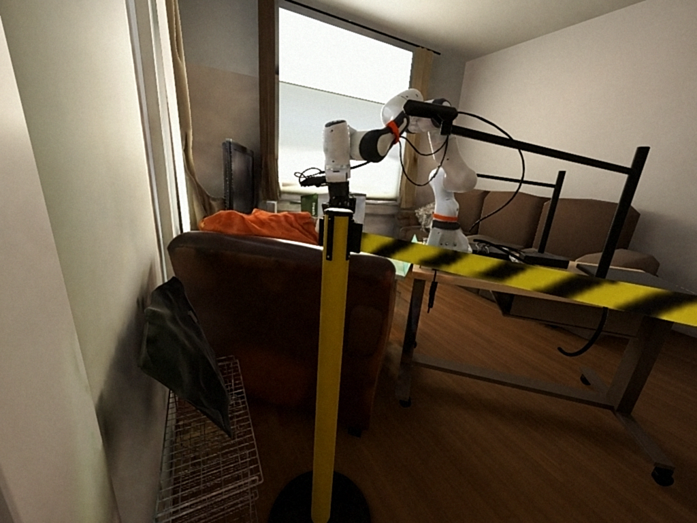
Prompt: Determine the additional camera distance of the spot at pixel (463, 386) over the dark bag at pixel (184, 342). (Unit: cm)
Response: 94 cm

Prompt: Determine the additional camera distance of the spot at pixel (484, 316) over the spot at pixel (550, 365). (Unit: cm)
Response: 62 cm

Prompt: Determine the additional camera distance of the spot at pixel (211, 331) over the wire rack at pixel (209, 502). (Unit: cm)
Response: 64 cm

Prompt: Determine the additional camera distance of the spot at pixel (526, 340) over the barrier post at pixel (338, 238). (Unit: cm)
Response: 154 cm

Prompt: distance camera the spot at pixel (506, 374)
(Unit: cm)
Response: 160 cm

